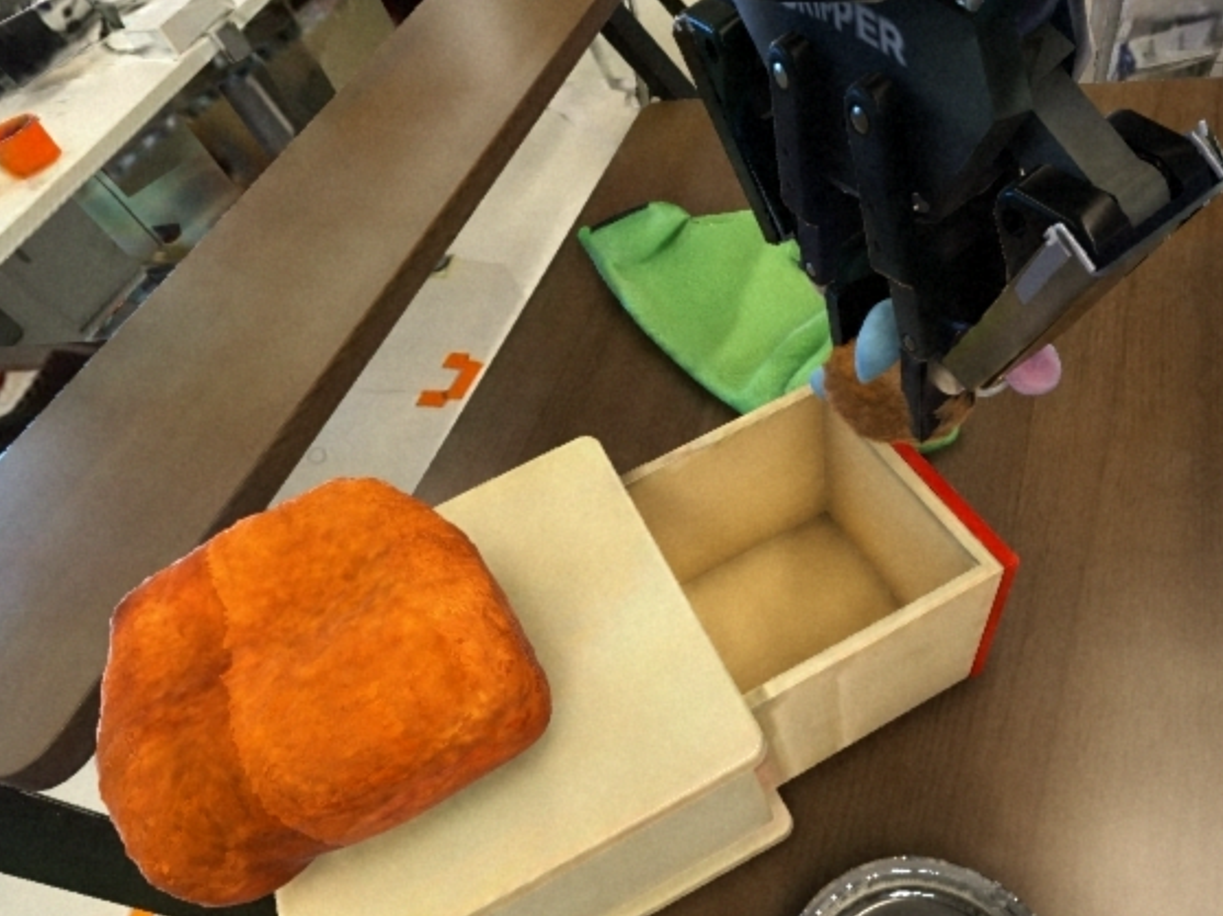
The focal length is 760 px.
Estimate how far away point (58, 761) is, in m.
0.26
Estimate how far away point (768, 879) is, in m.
0.31
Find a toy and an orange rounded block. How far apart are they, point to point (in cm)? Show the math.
Toy: pixel (873, 369), depth ~ 20.7 cm
Orange rounded block: pixel (275, 660), depth ~ 19.6 cm
Offset in the image plane ~ 17.5 cm
Depth offset = 20.7 - 19.6 = 1.1 cm
Straight-line distance = sqrt(offset in the image plane**2 + depth offset**2) = sqrt(17.5**2 + 1.1**2) = 17.5 cm
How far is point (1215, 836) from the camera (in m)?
0.28
